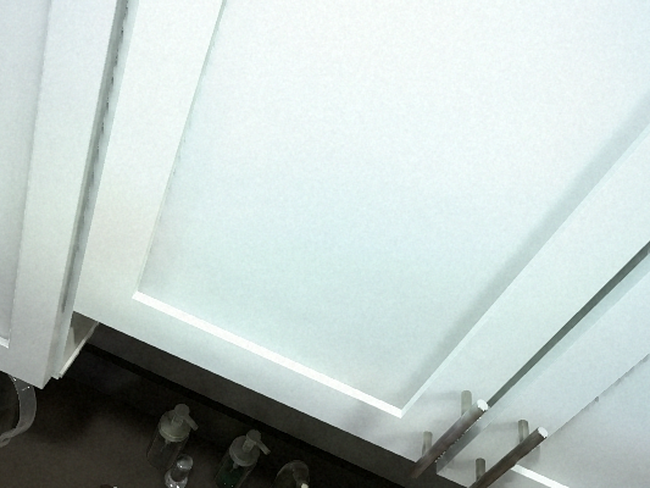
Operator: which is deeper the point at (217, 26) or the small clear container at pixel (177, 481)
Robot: the small clear container at pixel (177, 481)
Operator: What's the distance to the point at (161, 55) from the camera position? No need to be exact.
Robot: approximately 44 centimeters
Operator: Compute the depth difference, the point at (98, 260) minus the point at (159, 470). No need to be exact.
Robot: approximately -59 centimeters
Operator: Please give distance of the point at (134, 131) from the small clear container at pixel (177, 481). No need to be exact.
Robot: approximately 86 centimeters
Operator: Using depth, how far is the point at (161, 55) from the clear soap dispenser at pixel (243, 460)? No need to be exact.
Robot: approximately 87 centimeters
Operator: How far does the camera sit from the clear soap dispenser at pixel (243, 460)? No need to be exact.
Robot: approximately 112 centimeters
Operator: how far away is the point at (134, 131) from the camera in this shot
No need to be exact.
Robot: approximately 49 centimeters
